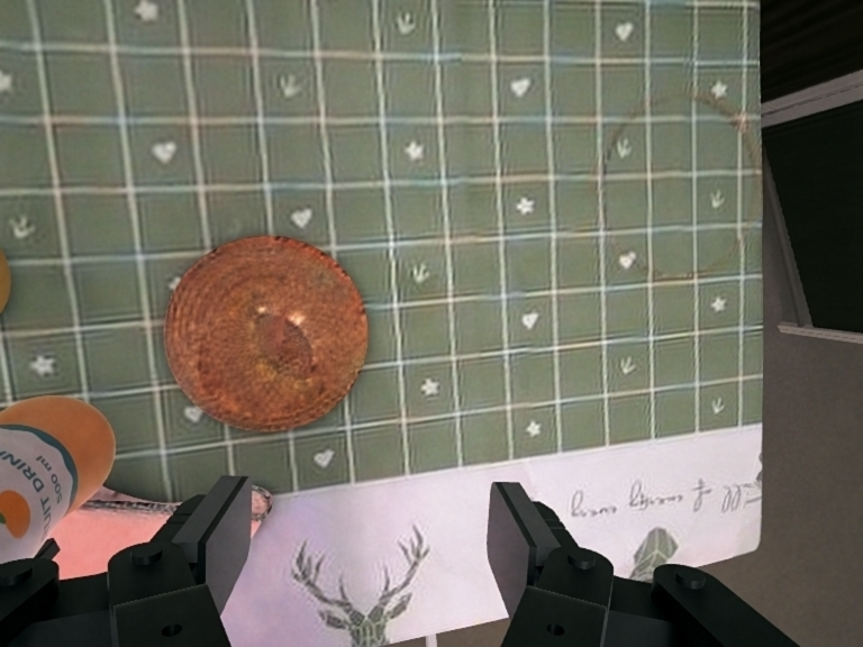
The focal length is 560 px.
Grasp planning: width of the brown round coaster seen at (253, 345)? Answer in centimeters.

about 15.4 cm

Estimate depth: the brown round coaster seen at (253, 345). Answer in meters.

about 0.440 m

